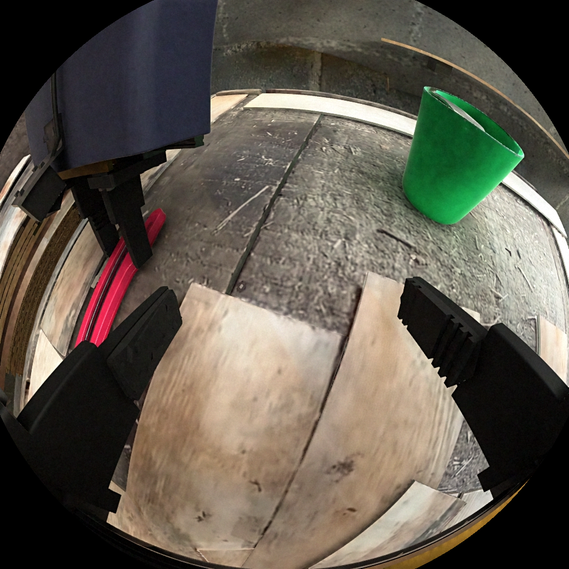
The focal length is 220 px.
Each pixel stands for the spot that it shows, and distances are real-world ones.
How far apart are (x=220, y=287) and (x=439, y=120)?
0.547ft

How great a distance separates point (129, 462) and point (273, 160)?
25.8 centimetres

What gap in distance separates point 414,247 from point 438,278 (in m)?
0.03

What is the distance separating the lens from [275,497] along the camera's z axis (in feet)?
0.24

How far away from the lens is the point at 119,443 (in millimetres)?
31

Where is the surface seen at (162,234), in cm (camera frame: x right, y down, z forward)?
(-9.2, -3.8, 14.3)

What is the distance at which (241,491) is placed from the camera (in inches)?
2.97

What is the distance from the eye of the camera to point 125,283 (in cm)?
12.1

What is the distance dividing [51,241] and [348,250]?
179.3 cm

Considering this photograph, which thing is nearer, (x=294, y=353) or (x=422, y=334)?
(x=422, y=334)

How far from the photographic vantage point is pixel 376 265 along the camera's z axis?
125 mm

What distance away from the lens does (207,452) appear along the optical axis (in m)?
0.08

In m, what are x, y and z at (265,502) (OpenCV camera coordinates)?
(-0.010, 0.116, 0.073)

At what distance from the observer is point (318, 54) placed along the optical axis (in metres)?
0.26

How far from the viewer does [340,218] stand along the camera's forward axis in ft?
0.46

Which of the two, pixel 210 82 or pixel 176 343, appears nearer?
pixel 210 82

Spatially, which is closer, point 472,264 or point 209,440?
point 209,440
